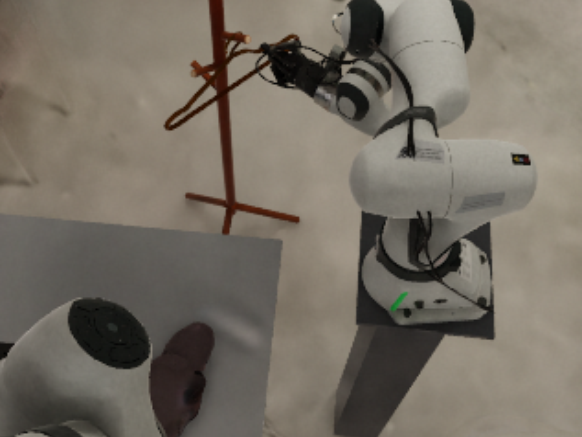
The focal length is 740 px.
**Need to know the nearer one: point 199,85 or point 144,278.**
Point 144,278.

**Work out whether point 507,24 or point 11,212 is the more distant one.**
Point 507,24.

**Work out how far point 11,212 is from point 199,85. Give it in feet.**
2.9 ft.

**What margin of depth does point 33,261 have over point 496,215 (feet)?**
2.2 ft.

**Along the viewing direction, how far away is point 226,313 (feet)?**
5.6 ft.

